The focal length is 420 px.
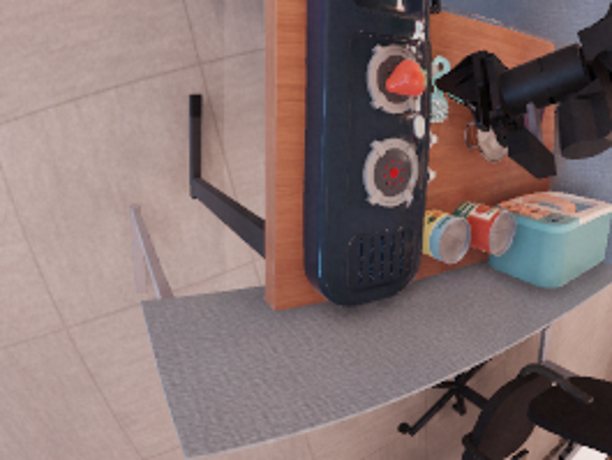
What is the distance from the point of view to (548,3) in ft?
2.52

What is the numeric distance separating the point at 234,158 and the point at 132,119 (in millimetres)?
311

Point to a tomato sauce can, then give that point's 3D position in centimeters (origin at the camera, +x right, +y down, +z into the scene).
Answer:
[499,227], at (28.4, 0.4, 57.7)

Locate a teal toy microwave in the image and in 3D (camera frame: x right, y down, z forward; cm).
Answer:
[550, 227], at (35.8, 0.9, 55.0)

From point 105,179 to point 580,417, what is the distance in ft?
5.47

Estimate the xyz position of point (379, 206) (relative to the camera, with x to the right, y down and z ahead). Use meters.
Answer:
(0.088, -0.026, 0.498)

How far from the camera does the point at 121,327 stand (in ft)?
3.80

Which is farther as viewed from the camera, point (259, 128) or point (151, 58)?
point (259, 128)

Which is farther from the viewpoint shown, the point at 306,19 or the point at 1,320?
the point at 1,320

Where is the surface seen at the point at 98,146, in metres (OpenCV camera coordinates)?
(-0.546, -0.208, 1.000)

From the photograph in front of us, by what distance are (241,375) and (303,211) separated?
203 millimetres

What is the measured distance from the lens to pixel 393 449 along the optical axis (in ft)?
6.35

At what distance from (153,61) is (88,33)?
195mm

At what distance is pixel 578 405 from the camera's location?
3.998ft

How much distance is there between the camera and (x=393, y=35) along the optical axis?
1.472 feet

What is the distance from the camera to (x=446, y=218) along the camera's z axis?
55.9 cm

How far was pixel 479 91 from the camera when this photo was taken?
444 mm

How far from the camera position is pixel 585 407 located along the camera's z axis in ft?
3.91

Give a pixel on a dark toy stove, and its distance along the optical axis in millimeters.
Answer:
(356, 223), 488 millimeters

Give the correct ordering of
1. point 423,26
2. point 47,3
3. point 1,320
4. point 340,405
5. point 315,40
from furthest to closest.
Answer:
point 1,320, point 47,3, point 423,26, point 315,40, point 340,405
